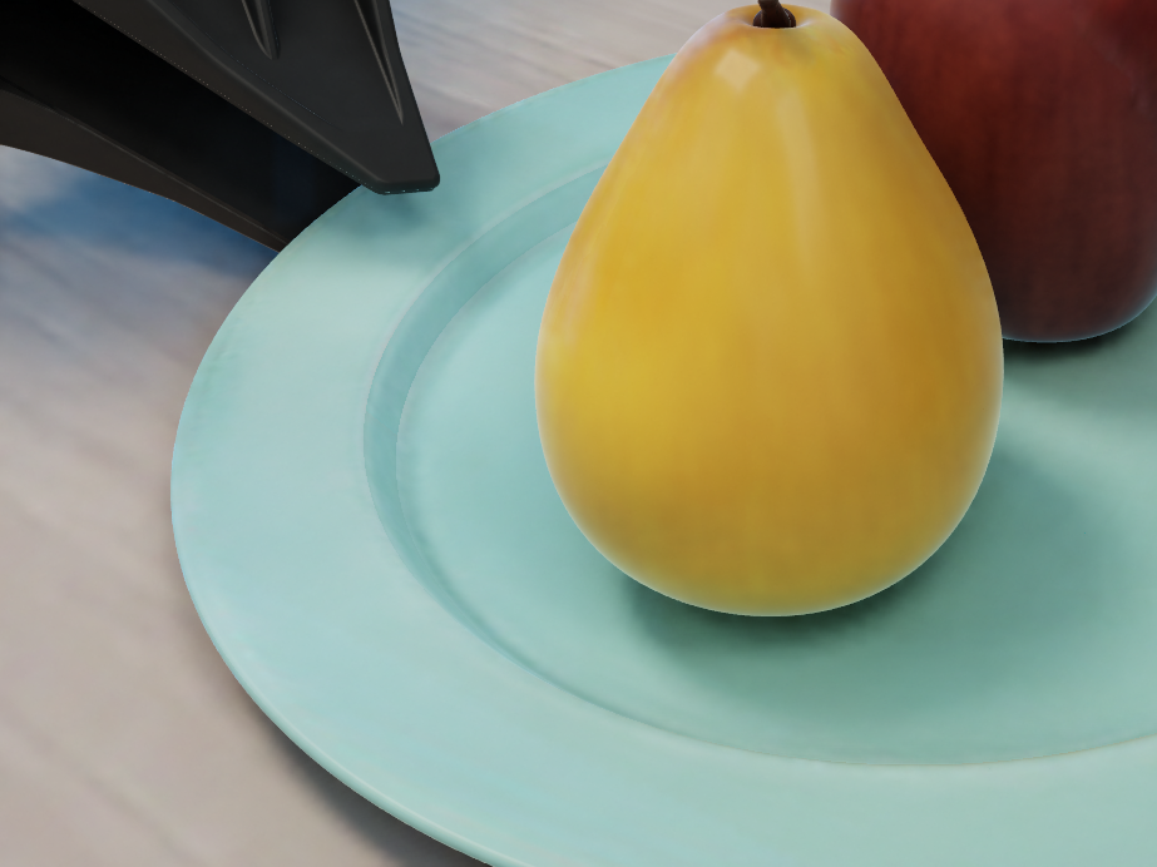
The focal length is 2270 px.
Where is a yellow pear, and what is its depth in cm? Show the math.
Pixel: (821, 280)
Opposite edges: (642, 583), (913, 125)
Apparent span = √((913 - 642)² + (583 - 125)²) = 532 px
Actual span ≈ 7.3 cm
Distance from the camera = focal length · actual span / apparent span = 2270 · 7.3 / 532 = 31.1 cm
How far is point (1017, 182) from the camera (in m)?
0.350
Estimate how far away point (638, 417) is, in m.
0.302
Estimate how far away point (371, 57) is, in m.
0.415
